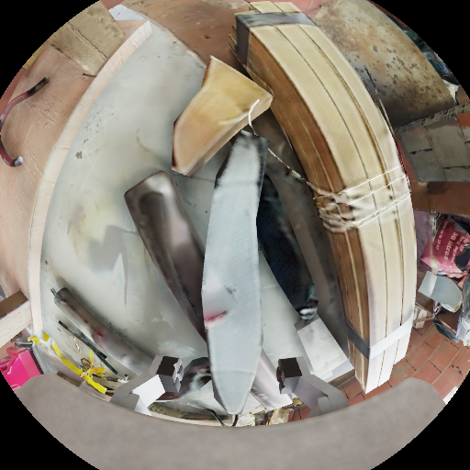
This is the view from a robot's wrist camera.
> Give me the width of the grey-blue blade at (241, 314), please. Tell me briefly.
It's about 0.031 meters across.
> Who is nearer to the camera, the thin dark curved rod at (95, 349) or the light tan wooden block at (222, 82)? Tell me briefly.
The light tan wooden block is closest.
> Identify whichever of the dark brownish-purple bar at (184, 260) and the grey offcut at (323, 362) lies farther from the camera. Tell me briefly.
The grey offcut is the farther one.
